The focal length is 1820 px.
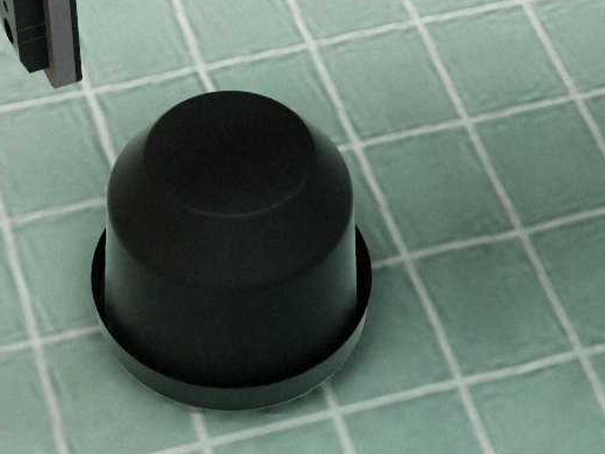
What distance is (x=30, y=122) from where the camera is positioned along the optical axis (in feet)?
1.958

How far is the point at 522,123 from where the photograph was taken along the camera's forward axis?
60.2 cm

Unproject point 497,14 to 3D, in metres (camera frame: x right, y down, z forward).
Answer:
(0.067, -0.073, 0.633)

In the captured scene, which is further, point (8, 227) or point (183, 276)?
point (8, 227)

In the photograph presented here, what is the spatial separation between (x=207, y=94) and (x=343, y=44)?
0.399 ft

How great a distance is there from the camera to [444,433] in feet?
1.727

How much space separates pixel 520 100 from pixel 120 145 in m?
0.134

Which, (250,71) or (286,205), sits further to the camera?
(250,71)

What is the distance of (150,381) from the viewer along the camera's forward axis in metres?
0.525

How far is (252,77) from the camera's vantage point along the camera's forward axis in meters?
0.612

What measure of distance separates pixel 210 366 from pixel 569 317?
0.114 meters

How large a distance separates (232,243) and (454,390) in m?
0.091

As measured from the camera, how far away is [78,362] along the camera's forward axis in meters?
0.538

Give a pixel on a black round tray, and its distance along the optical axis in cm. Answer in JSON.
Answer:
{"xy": [328, 368], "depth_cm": 52.8}

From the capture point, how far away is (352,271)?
52.6 centimetres

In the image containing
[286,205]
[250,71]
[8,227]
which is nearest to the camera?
[286,205]

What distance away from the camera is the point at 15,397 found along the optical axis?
0.530m

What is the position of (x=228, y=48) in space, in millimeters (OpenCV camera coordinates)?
(-25, -61, 620)
